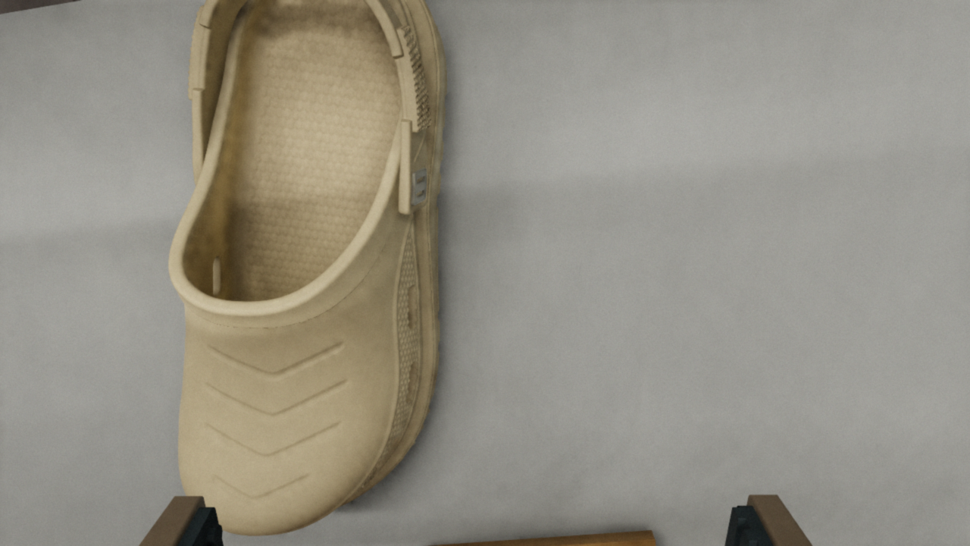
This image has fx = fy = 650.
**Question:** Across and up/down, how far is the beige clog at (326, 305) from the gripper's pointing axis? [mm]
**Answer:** left: 58 mm / down: 28 mm

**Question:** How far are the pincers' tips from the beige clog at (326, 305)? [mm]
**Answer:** 143 mm

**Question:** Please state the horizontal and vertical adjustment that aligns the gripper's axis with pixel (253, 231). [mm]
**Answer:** left: 104 mm / down: 22 mm

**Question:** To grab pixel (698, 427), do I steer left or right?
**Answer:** right

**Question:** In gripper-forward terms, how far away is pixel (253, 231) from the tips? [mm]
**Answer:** 192 mm

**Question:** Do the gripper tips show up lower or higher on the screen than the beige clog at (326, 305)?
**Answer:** lower

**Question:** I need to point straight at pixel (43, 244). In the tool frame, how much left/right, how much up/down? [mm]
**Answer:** left: 226 mm / down: 40 mm

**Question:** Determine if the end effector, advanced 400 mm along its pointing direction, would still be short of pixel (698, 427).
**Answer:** no

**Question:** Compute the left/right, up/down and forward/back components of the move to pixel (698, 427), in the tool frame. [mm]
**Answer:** right: 109 mm / down: 124 mm / forward: 183 mm

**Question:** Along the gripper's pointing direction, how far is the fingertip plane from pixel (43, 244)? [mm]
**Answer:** 224 mm

